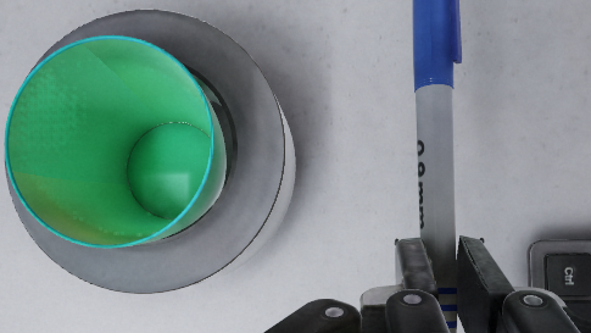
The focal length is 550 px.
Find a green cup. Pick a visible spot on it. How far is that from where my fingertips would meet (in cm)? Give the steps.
Where the fingertips would meet: at (438, 271), depth: about 17.1 cm
Green cup: at (109, 151), depth: about 26.0 cm
Forward = object depth - fingertip depth = 26.0 - 17.1 = 8.9 cm
Right of the fingertips: about -13.6 cm
Down from the fingertips: about -5.0 cm
Total distance = sqrt(forward^2 + right^2 + down^2) = sqrt(8.9^2 + (-13.6)^2 + (-5.0)^2) = 17.0 cm
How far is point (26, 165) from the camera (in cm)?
20.7
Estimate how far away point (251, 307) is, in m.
0.272
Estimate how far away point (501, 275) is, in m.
0.143
